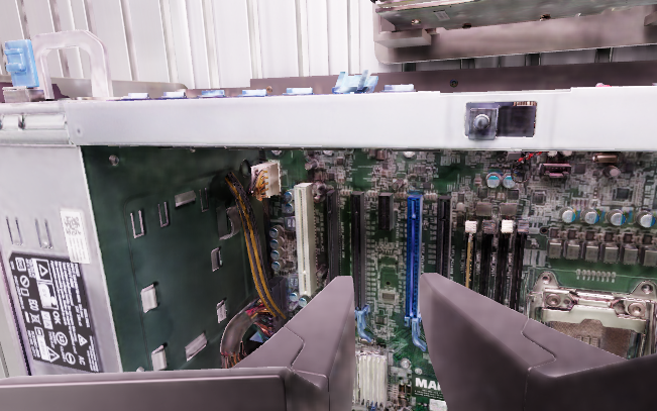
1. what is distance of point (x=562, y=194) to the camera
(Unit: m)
0.256 meters
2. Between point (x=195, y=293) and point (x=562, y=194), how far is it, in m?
0.239 meters
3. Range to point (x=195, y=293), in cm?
27.0 centimeters
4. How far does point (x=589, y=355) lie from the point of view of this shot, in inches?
2.3 inches
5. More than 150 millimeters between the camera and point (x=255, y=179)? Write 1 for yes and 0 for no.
1
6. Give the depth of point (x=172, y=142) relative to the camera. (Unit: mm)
167 millimeters
